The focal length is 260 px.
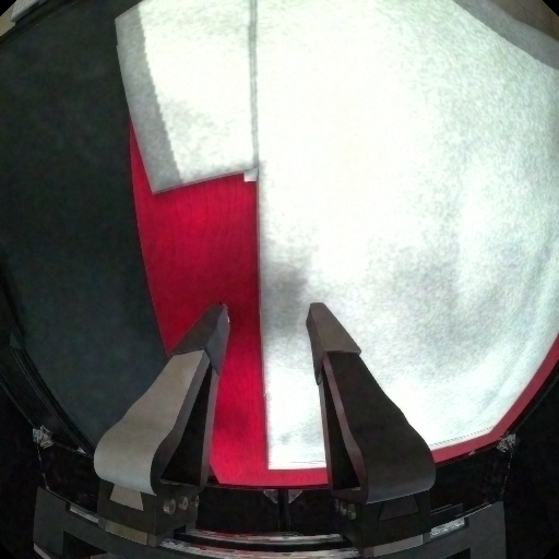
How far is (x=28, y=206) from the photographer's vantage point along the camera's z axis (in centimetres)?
17.9

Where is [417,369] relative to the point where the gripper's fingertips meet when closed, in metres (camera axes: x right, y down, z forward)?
(0.099, 0.047, 0.042)

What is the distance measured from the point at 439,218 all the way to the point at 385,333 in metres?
0.069

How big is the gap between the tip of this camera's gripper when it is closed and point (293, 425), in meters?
0.116

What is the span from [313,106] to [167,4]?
0.281 ft

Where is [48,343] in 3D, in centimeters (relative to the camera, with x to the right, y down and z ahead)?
(-31.9, 8.8, 25.9)

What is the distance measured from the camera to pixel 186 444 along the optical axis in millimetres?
84

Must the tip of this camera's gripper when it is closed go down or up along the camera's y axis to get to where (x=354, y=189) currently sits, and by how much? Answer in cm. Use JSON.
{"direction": "up", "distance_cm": 5.3}

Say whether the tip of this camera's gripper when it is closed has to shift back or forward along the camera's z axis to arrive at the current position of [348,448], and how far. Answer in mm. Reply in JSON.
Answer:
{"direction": "back", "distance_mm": 53}

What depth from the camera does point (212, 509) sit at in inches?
14.24

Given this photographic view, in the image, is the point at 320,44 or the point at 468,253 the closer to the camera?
the point at 320,44

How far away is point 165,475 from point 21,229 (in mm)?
296

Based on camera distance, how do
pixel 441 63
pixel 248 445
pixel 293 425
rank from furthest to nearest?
pixel 248 445, pixel 293 425, pixel 441 63

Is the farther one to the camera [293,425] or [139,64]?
[293,425]

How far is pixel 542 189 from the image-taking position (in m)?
0.099

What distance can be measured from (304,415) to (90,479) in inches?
22.68

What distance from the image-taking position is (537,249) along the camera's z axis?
0.382ft

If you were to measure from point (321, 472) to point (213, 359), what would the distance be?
24.0 centimetres

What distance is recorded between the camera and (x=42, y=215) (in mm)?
185

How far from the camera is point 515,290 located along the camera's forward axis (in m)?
0.130

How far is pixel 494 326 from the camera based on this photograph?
143 millimetres

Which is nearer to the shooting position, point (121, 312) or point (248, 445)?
point (248, 445)

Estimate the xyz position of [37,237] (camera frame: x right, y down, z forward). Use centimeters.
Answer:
(-25.6, -4.5, 19.5)

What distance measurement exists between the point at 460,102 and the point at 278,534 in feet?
0.853

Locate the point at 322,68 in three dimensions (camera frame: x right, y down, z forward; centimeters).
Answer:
(1.7, -8.5, 8.2)

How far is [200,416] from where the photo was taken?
88 mm

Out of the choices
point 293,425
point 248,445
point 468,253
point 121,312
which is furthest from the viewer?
point 121,312
